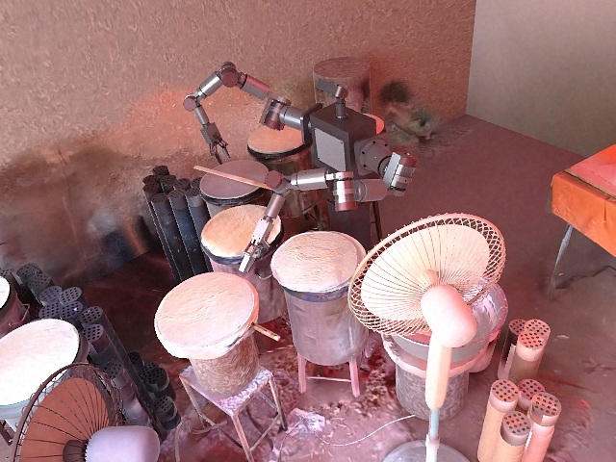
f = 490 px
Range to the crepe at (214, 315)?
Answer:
Roughly 1.88 m.
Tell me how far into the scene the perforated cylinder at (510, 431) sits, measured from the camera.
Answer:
Roughly 1.82 m.
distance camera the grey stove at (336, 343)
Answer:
Roughly 2.22 m.
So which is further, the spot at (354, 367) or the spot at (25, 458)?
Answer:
The spot at (354, 367).
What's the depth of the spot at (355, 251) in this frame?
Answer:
Roughly 2.15 m.
